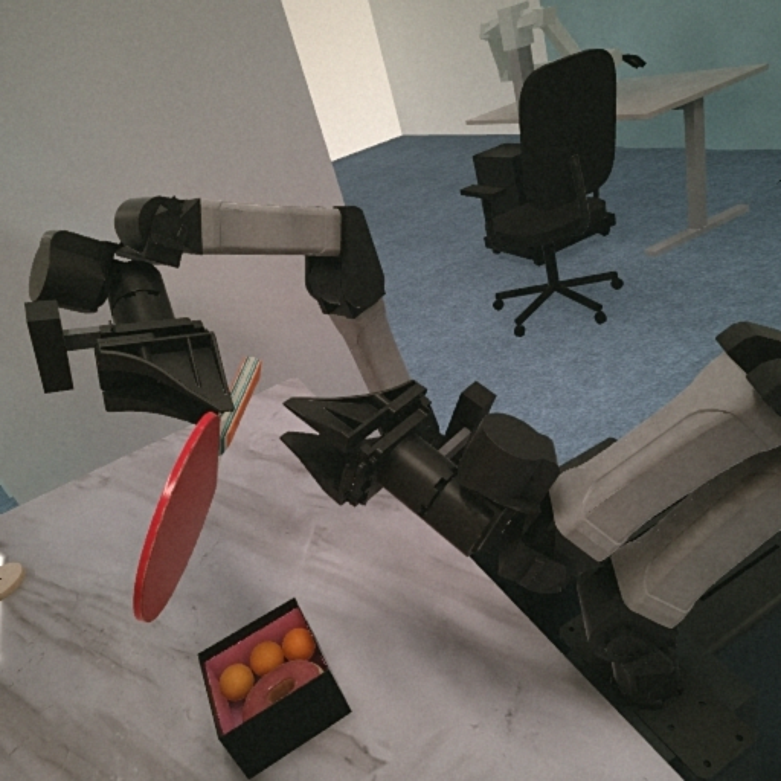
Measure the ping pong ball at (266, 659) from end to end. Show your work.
True size ≈ 3.3 cm
Edges: (257, 645), (273, 669)
Size in the image = √((273 - 257)² + (669 - 645)²) = 29 px
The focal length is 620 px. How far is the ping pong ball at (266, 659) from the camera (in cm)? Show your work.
Depth = focal length × true size / size in the image = 620 × 3.3 / 29 = 70.6 cm
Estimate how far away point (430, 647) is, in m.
0.735
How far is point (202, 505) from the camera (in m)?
0.528
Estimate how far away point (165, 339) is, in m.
0.552
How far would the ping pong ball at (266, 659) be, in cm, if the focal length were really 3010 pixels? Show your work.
Depth = focal length × true size / size in the image = 3010 × 3.3 / 29 = 342.5 cm
